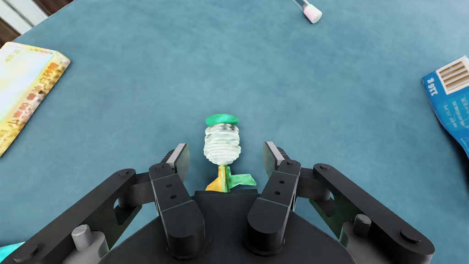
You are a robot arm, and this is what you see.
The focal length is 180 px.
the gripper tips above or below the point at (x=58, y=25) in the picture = below
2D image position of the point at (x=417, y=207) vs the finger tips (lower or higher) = lower
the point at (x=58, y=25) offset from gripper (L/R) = left by 26 cm
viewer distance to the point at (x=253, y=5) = 31 cm
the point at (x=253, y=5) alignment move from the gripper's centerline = right by 5 cm, up by 18 cm
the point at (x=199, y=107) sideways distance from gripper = left by 3 cm
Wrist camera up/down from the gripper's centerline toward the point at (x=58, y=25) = up
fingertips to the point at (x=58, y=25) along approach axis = 18 cm
